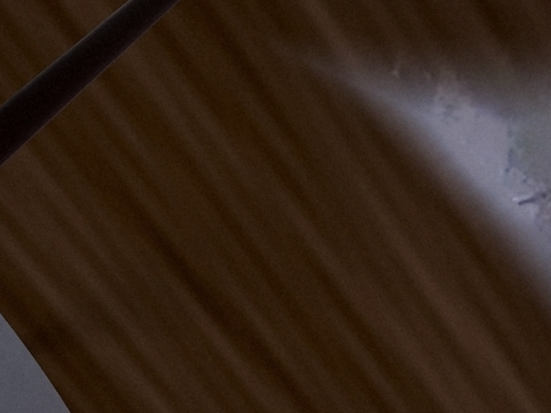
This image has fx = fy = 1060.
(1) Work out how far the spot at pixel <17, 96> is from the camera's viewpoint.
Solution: 58.6 cm.
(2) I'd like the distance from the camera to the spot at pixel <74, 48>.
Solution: 65.6 cm.
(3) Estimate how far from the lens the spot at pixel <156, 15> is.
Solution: 75.4 cm.
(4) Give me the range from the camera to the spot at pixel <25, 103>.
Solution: 58.0 cm.
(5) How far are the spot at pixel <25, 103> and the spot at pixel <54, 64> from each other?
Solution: 5.8 cm.
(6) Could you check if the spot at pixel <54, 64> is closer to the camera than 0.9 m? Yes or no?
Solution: Yes.
